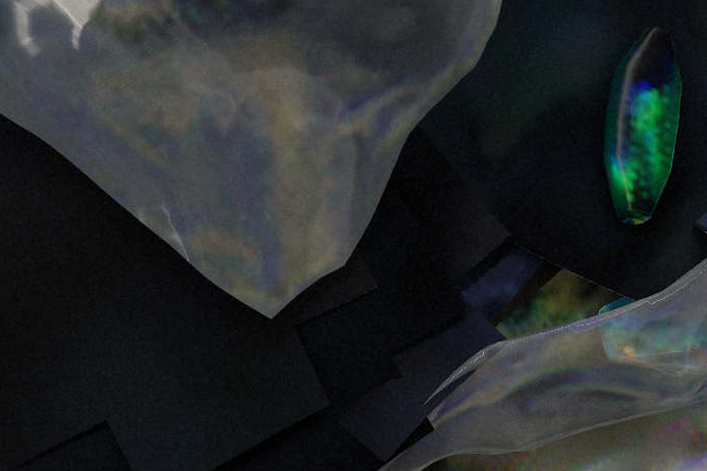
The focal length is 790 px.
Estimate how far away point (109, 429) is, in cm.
17.7
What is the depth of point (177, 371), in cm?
18.2
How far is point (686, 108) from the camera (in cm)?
23.7
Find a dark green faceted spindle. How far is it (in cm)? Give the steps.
Location: (640, 98)
Edge pixels: (605, 121), (677, 129)
Apparent size = sqrt((677 - 605)**2 + (129 - 121)**2) = 72 px
Actual size ~ 2.0 cm
Distance = focal length * actual size / apparent size = 790 * 2.0 / 72 = 21.9 cm
